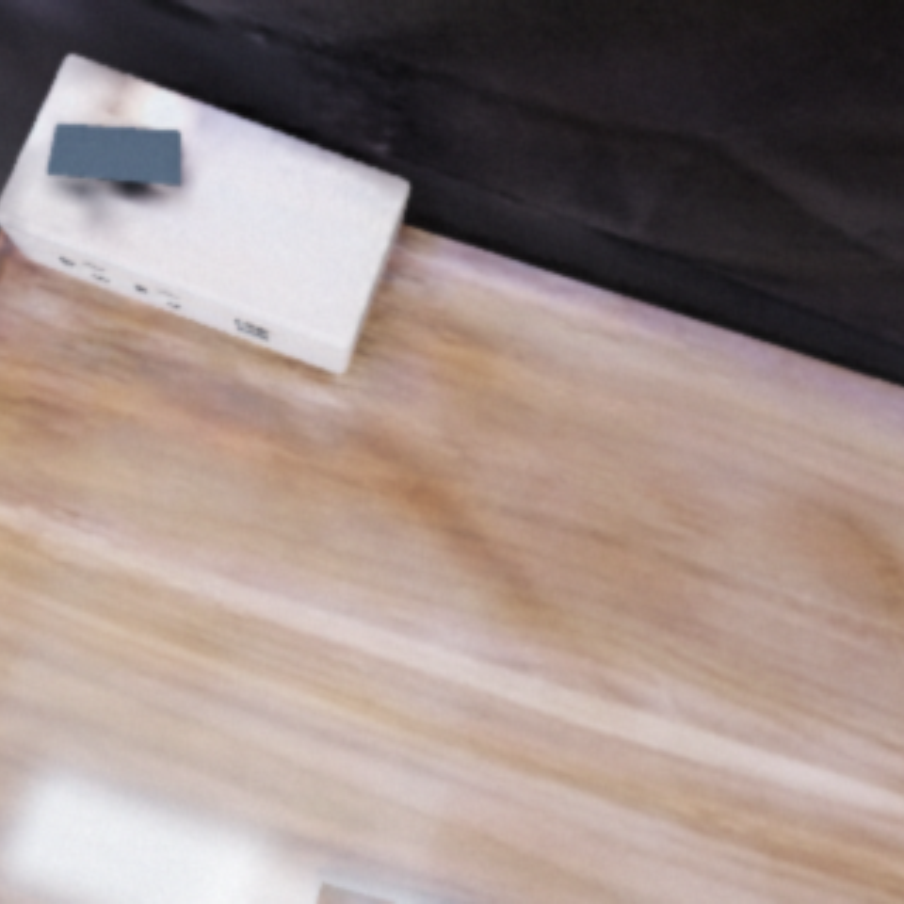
What would a ruler say the white power outlet box seen at (309, 258) is, lengthwise? Answer in centimeters. Tell me briefly. Estimated 13.9 centimeters.
depth of the white power outlet box seen at (309, 258)
Answer in centimeters. Tell me briefly. Estimated at 34.6 centimeters.
Would you say the white power outlet box seen at (309, 258) is wider than 3.7 centimeters? Return a boolean. True
